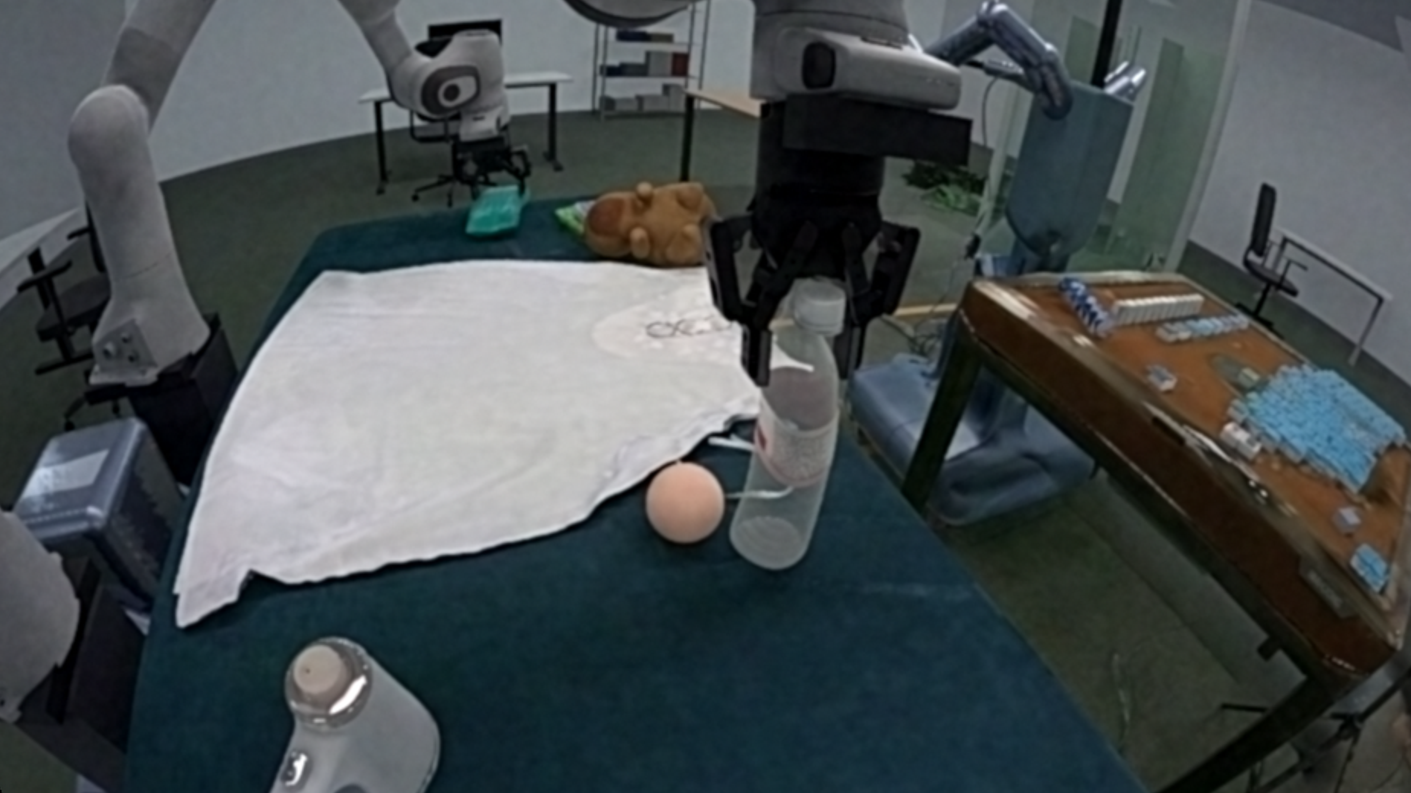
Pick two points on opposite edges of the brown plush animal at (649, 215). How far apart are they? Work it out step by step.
Real size ≈ 12.1 cm
Opposite edges: (649, 184), (649, 260)
Apparent size = 260 − 184 = 76 px
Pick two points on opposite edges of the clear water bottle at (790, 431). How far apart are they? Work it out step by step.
Real size ≈ 5.6 cm
Opposite edges: (756, 424), (835, 440)
Apparent size = √((835 − 756)² + (440 − 424)²) = 81 px
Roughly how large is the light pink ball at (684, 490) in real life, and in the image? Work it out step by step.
Real size ≈ 6.1 cm
Opposite edges: (684, 463), (684, 541)
Apparent size = 541 − 463 = 78 px
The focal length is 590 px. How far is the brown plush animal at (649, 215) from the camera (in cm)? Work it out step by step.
Depth = focal length × real size / apparent size = 590 × 12.1 / 76 = 93.9 cm
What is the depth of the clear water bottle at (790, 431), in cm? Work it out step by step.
Depth = focal length × real size / apparent size = 590 × 5.6 / 81 = 40.8 cm
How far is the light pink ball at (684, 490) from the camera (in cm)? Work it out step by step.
Depth = focal length × real size / apparent size = 590 × 6.1 / 78 = 46.1 cm
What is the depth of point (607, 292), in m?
0.81
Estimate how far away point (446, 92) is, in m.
0.77
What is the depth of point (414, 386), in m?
0.59
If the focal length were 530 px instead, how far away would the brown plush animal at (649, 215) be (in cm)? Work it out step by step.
Depth = focal length × real size / apparent size = 530 × 12.1 / 76 = 84.4 cm
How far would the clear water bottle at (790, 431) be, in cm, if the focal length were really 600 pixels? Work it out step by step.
Depth = focal length × real size / apparent size = 600 × 5.6 / 81 = 41.5 cm
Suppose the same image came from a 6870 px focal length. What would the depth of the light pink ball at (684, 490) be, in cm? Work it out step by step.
Depth = focal length × real size / apparent size = 6870 × 6.1 / 78 = 537.3 cm
